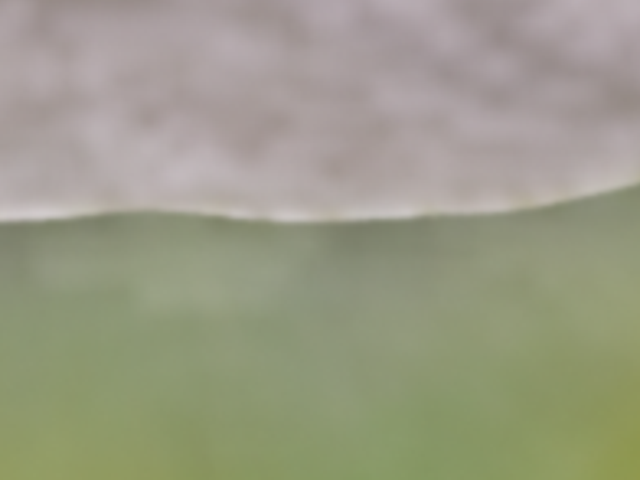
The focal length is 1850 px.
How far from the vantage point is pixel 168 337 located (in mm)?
319

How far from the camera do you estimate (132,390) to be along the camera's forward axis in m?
0.325

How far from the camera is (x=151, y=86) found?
25.3 cm

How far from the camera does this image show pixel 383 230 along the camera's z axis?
12.16 inches

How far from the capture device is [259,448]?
1.090ft

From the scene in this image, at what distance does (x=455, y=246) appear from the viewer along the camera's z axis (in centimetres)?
31.1

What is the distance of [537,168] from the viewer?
0.265m

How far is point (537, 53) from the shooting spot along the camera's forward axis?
25.2 cm

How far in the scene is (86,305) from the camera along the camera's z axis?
31.6cm
